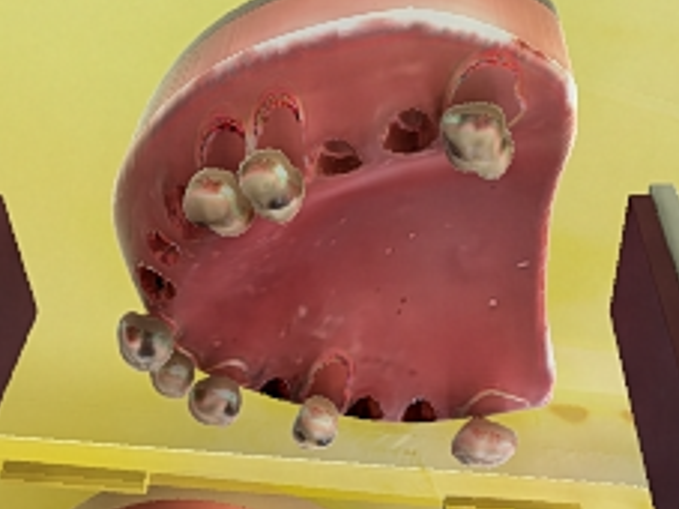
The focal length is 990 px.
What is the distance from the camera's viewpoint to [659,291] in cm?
12.0

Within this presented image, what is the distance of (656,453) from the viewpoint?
122mm

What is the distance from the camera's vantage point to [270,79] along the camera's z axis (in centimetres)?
12.6

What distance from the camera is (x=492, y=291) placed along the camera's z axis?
15.5 cm

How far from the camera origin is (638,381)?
5.15 inches

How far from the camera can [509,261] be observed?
0.15 m

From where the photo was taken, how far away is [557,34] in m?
0.13

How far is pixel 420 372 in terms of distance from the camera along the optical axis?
15.9 cm

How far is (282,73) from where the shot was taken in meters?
0.13
